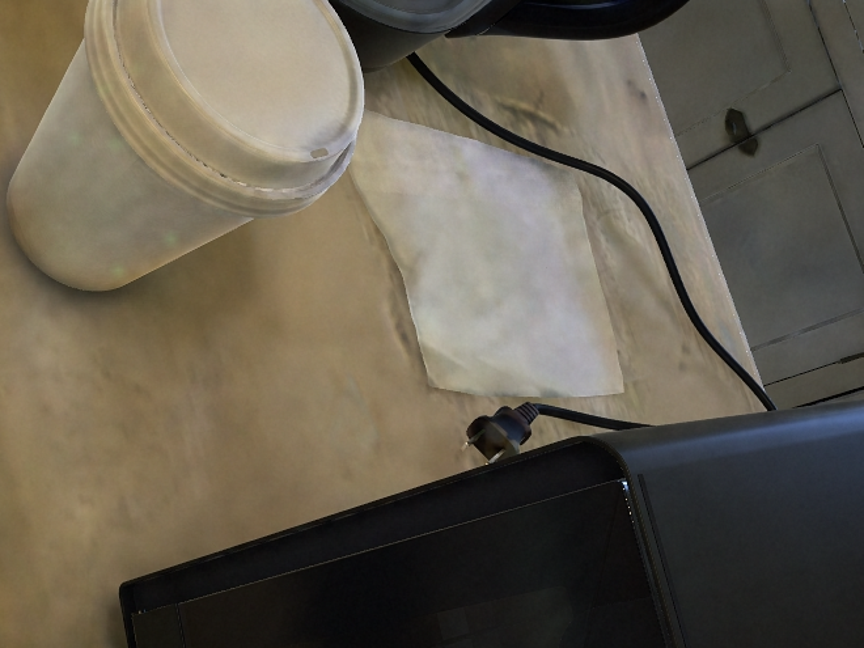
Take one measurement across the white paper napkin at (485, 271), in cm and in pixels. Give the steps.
Physical span ≈ 14.1 cm
Edge pixels: (453, 134), (515, 396)
Span in the image = √((515 − 453)² + (396 − 134)²) = 269 px
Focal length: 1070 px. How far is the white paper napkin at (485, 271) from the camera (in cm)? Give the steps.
Distance from the camera = focal length × physical span ÷ span in the image = 1070 × 14.1 ÷ 269 = 56.1 cm
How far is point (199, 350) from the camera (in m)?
0.415
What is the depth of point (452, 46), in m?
0.575
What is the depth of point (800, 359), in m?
1.555
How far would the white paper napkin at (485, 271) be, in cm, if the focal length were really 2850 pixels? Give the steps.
Distance from the camera = focal length × physical span ÷ span in the image = 2850 × 14.1 ÷ 269 = 149.4 cm
